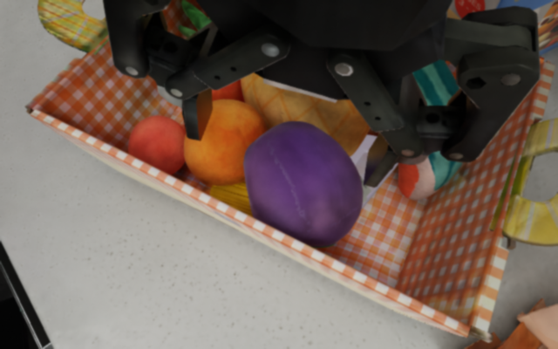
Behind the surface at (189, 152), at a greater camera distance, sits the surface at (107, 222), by 43 mm.
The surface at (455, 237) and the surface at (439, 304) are 44 mm apart.
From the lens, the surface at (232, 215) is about 216 mm away.
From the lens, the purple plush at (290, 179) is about 221 mm away.
